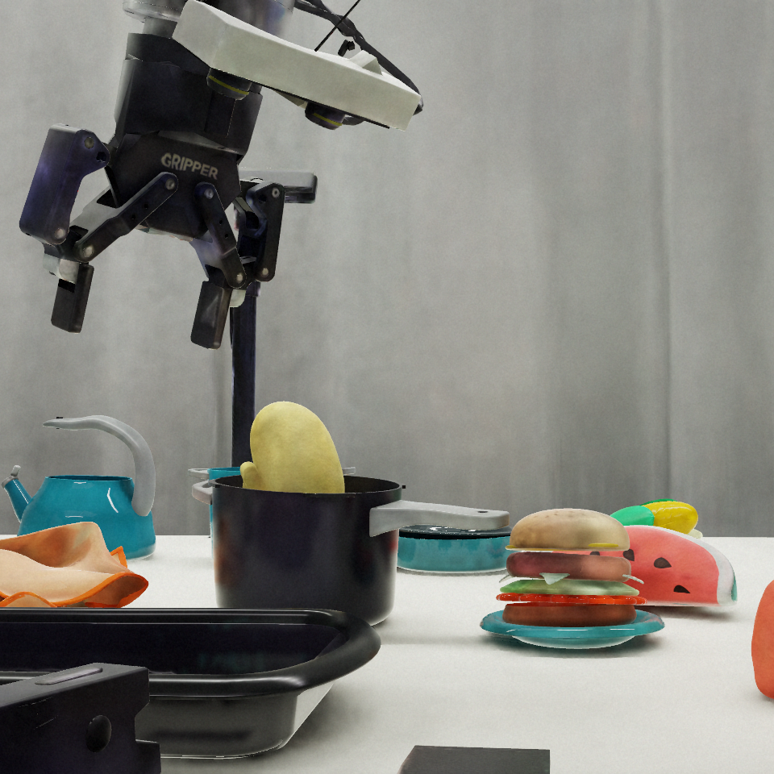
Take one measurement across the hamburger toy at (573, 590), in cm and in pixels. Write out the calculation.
True span ≈ 7.4 cm
Opposite edges: (501, 587), (639, 593)
Span in pixels = √((639 - 501)² + (593 - 587)²) = 138 px
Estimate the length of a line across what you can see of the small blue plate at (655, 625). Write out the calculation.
True span ≈ 9.4 cm
Opposite edges: (483, 628), (662, 628)
Span in pixels = 662 - 483 = 179 px
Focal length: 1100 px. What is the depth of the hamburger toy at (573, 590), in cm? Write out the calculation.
Depth = focal length · true span / span in pixels = 1100 · 7.4 / 138 = 59.0 cm
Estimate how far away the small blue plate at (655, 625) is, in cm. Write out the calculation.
Depth = focal length · true span / span in pixels = 1100 · 9.4 / 179 = 57.8 cm
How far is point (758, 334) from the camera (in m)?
1.282
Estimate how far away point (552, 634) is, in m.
0.560
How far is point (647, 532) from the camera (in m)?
0.710
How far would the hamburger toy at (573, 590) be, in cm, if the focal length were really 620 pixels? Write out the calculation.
Depth = focal length · true span / span in pixels = 620 · 7.4 / 138 = 33.2 cm
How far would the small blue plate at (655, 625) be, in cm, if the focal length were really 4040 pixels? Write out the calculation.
Depth = focal length · true span / span in pixels = 4040 · 9.4 / 179 = 212.2 cm
